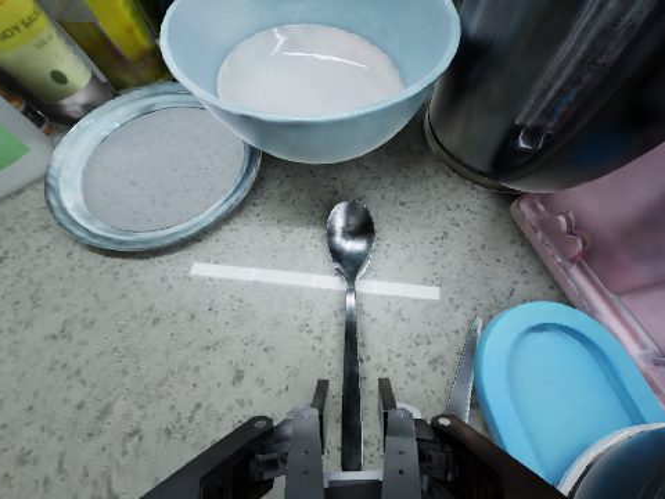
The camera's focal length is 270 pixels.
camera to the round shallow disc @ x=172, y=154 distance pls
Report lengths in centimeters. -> Its depth is about 27.8 cm.
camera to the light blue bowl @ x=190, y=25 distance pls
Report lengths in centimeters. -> Its depth is about 22.6 cm.
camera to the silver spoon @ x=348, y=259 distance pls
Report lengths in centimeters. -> Its depth is about 22.0 cm.
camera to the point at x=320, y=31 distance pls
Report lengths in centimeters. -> Its depth is about 28.0 cm.
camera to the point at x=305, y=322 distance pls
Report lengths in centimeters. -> Its depth is about 20.4 cm.
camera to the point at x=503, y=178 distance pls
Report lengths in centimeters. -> Its depth is about 18.3 cm.
